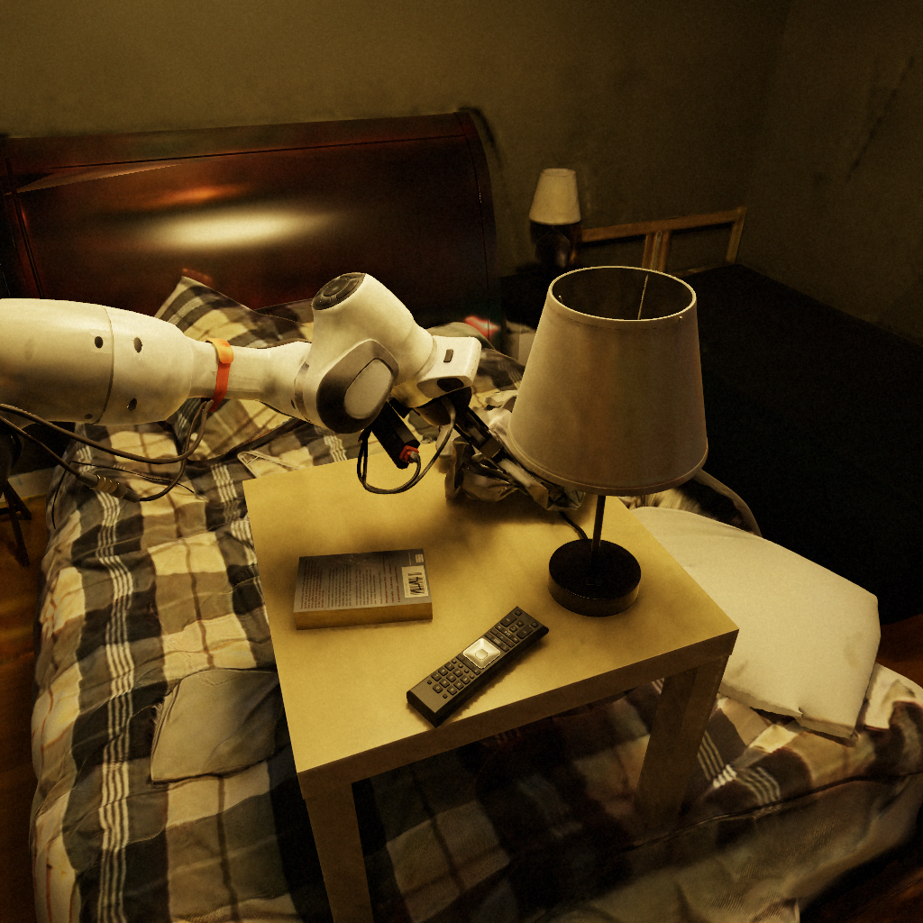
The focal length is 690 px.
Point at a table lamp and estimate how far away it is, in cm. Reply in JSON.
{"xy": [625, 406], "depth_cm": 66.7}
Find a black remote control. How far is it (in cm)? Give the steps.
Pixel: (488, 662)
Endpoints: (419, 711), (531, 616)
Size in pixels = √((531 - 419)² + (711 - 616)²) = 147 px
Real size ≈ 17.9 cm
Depth = focal length × real size / size in pixels = 690 × 17.9 / 147 = 84.0 cm
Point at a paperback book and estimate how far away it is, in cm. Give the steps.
Pixel: (370, 577)
Endpoints: (294, 593), (429, 583)
Size in pixels = √((429 - 294)² + (593 - 583)²) = 135 px
Real size ≈ 17.0 cm
Depth = focal length × real size / size in pixels = 690 × 17.0 / 135 = 86.9 cm
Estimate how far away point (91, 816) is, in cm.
105.6
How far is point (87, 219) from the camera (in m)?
2.159
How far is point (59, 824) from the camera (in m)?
1.064
